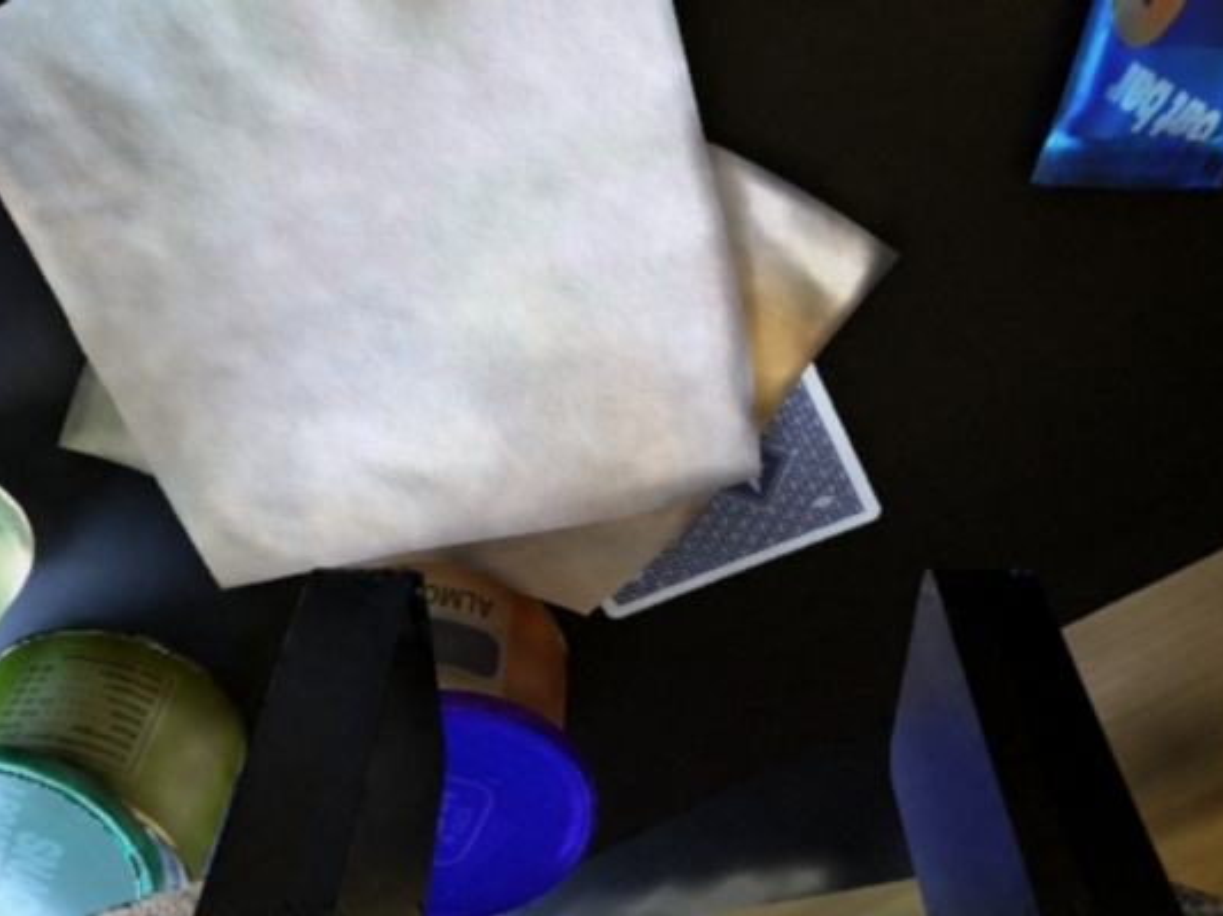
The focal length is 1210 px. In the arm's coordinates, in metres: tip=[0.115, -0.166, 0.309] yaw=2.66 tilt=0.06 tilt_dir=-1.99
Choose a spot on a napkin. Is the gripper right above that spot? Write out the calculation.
Napkin: at (827, 267)
Where the gripper would land: (637, 11)
Gap right in the picture ≈ 0.049 m
Gap up in the picture ≈ -0.063 m
Picture right, in the arm's axes = (cos(yaw), sin(yaw)) = (cos(2.66), sin(2.66)) = (-0.886, 0.463)
Picture up, in the arm's axes = (-sin(yaw), cos(yaw)) = (-0.463, -0.886)
Move = gap right · picture right + gap up · picture up = 0.049 · (-0.886, 0.463) + (-0.063) · (-0.463, -0.886) = (-0.014, 0.079) m
Target = tip + move = (0.115, -0.166) + (-0.014, 0.079) = (0.101, -0.087) m
Distance to move = √((-0.014)² + 0.079²) = 0.080 m
Lined up (within 0.02 m)? 0.080 ≥ 0.02, so no
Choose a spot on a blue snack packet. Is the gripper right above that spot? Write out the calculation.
Blue snack packet: at (1180, 115)
Where the gripper would land: (637, 11)
Gap right in the picture ≈ 0.122 m
Gap up in the picture ≈ -0.021 m
Picture right, in the arm's axes = (cos(yaw), sin(yaw)) = (cos(2.66), sin(2.66)) = (-0.886, 0.463)
Picture up, in the arm's axes = (-sin(yaw), cos(yaw)) = (-0.463, -0.886)
Move = gap right · picture right + gap up · picture up = 0.122 · (-0.886, 0.463) + (-0.021) · (-0.463, -0.886) = (-0.098, 0.075) m
Target = tip + move = (0.115, -0.166) + (-0.098, 0.075) = (0.017, -0.091) m
Distance to move = √((-0.098)² + 0.075²) = 0.123 m
Lined up (within 0.02 m)? 0.123 ≥ 0.02, so no
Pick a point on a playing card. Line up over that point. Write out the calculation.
Playing card: at (753, 515)
Where the gripper would land: (637, 11)
Gap right in the picture ≈ 0.035 m
Gap up in the picture ≈ -0.141 m
Picture right, in the arm's axes = (cos(yaw), sin(yaw)) = (cos(2.66), sin(2.66)) = (-0.886, 0.463)
Picture up, in the arm's axes = (-sin(yaw), cos(yaw)) = (-0.463, -0.886)
Move = gap right · picture right + gap up · picture up = 0.035 · (-0.886, 0.463) + (-0.141) · (-0.463, -0.886) = (0.034, 0.141) m
Target = tip + move = (0.115, -0.166) + (0.034, 0.141) = (0.149, -0.025) m
Distance to move = √(0.034² + 0.141²) = 0.145 m
Lined up before the move (within 0.02 m)? 0.145 ≥ 0.02, so no
